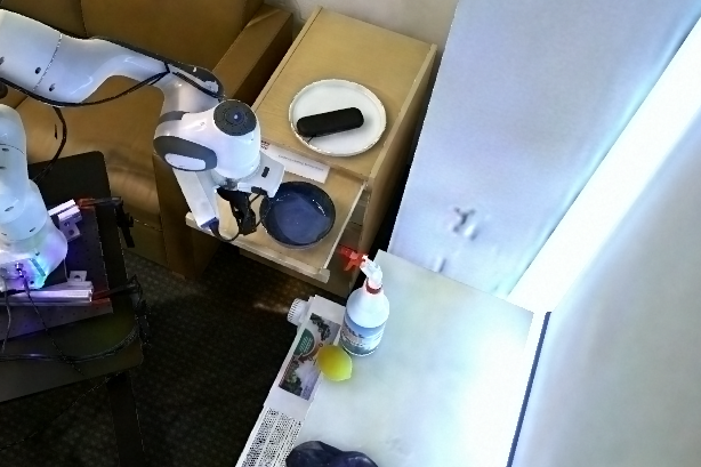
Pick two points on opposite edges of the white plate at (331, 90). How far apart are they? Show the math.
Physical span ≈ 26.6 cm
Opposite edges: (288, 117), (385, 117)
Apparent span = 385 - 288 = 97 px
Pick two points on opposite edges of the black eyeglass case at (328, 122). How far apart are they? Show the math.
Physical span ≈ 18.2 cm
Opposite edges: (298, 131), (361, 113)
Apparent span = √((361 - 298)² + (131 - 113)²) = 66 px
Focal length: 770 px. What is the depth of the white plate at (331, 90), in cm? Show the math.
Distance from the camera = focal length × physical span / apparent span = 770 × 26.6 / 97 = 211.2 cm
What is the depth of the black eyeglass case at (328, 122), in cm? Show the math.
Distance from the camera = focal length × physical span / apparent span = 770 × 18.2 / 66 = 212.3 cm
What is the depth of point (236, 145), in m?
1.25
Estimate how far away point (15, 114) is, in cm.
149.4
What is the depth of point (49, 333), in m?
1.63
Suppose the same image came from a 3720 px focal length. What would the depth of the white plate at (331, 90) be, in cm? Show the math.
Distance from the camera = focal length × physical span / apparent span = 3720 × 26.6 / 97 = 1020.1 cm
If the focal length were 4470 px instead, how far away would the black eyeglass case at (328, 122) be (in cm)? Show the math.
Distance from the camera = focal length × physical span / apparent span = 4470 × 18.2 / 66 = 1232.6 cm
